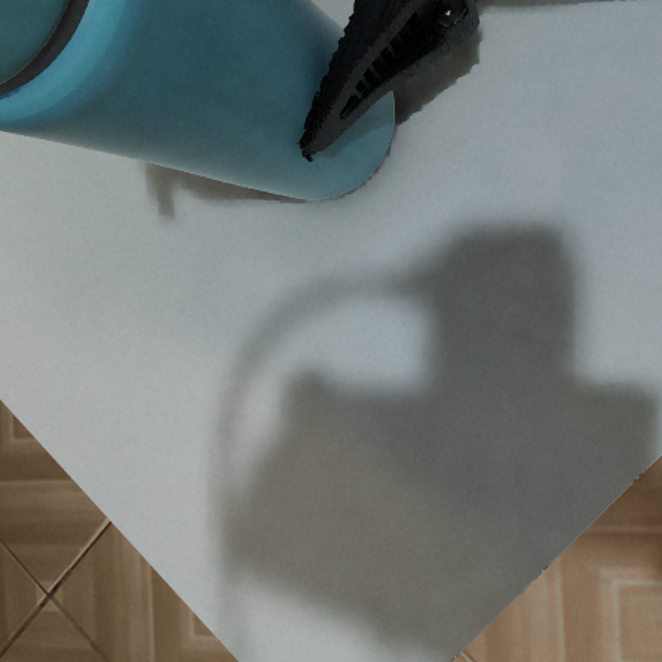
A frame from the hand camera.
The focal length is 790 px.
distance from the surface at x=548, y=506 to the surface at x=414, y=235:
0.131 m
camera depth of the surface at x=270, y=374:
0.376 m
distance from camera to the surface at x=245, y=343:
0.379 m
